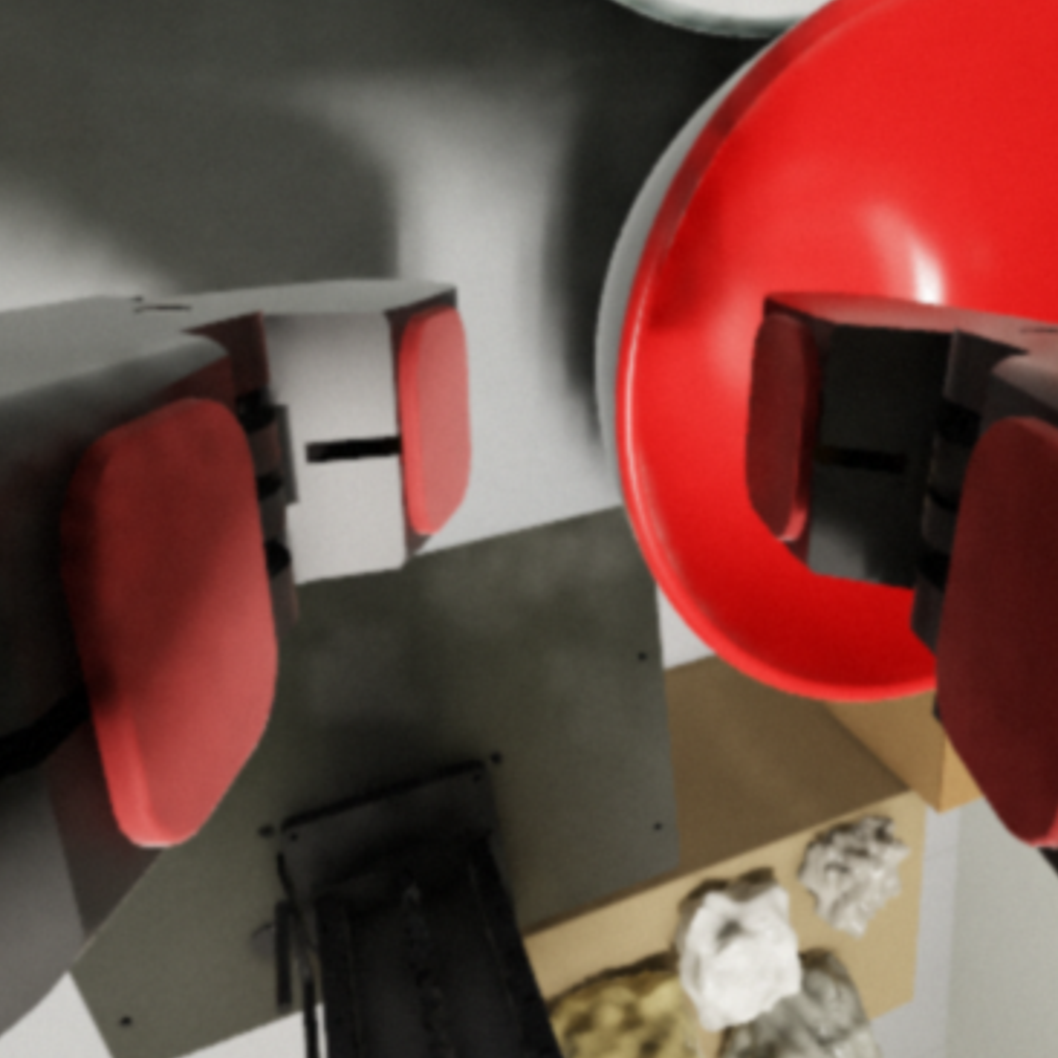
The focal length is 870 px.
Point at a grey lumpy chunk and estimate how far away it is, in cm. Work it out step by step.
Position in the image: (836, 868)
Edges: (815, 902), (907, 847)
Size in the image = sqrt((907 - 815)^2 + (902 - 847)^2) = 107 px
Real size ≈ 11.9 cm
Depth = focal length * real size / size in the image = 870 * 11.9 / 107 = 96.8 cm
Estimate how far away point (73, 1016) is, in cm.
113.9
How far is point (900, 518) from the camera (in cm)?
12.7
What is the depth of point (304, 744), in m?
0.69
